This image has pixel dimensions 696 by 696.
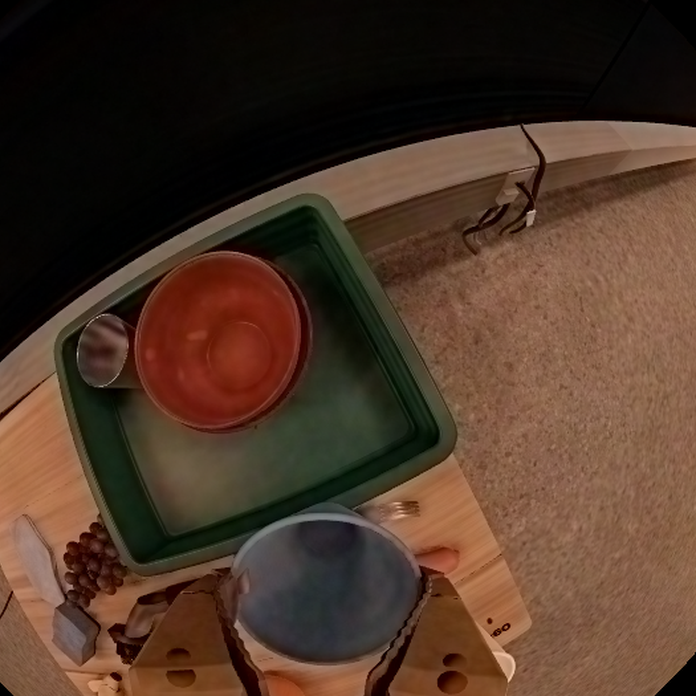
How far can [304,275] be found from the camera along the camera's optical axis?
33.8 centimetres

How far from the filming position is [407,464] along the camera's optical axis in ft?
0.77

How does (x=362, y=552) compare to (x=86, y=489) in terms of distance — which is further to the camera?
(x=86, y=489)

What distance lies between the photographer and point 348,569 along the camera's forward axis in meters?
0.17

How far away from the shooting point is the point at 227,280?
0.916ft

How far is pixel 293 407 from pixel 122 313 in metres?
0.21

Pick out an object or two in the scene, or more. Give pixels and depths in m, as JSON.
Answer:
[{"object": "metal fork", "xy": [397, 512], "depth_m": 0.292}, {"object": "grapes", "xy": [94, 564], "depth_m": 0.237}, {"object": "blue cup", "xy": [341, 606], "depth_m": 0.139}, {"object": "red bowl", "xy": [232, 301], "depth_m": 0.296}, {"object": "blue sponge", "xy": [89, 623], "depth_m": 0.229}]

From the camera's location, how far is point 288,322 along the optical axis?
0.28m

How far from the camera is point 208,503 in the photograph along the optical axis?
29.0 centimetres

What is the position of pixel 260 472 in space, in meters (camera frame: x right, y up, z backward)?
(-0.086, -0.124, -0.298)

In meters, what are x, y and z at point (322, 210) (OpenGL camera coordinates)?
(-0.022, 0.126, -0.277)

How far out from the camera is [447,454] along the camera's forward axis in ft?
0.78

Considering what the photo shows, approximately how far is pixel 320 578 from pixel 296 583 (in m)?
0.02

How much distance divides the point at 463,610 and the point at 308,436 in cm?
24.0

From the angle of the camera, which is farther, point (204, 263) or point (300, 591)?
point (204, 263)

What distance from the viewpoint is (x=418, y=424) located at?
30.3 cm

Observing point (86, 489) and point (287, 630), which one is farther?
point (86, 489)

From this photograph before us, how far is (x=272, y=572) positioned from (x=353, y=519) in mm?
73
